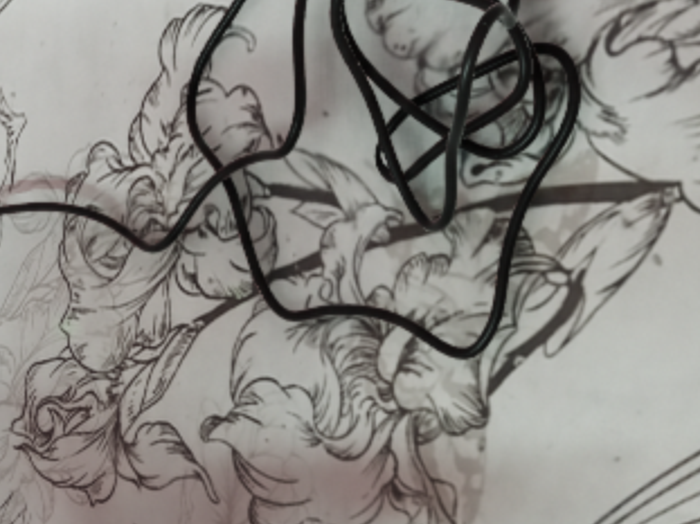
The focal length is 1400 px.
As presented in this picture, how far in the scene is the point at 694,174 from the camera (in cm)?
26.5

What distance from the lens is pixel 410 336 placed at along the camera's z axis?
31.3 centimetres

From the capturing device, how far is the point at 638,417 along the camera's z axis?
0.882 ft

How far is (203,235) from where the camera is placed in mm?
367

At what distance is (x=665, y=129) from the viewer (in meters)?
0.271

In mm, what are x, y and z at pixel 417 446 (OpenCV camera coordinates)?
(15, 41, 308)

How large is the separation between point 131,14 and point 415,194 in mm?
122

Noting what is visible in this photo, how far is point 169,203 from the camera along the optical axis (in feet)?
1.239

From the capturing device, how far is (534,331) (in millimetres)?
289

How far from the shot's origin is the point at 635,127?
27.6cm

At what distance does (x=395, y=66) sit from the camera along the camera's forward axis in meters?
0.324

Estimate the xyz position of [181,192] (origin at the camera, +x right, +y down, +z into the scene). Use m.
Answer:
(-0.044, -0.018, 0.375)

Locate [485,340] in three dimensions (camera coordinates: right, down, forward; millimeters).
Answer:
(29, 17, 295)
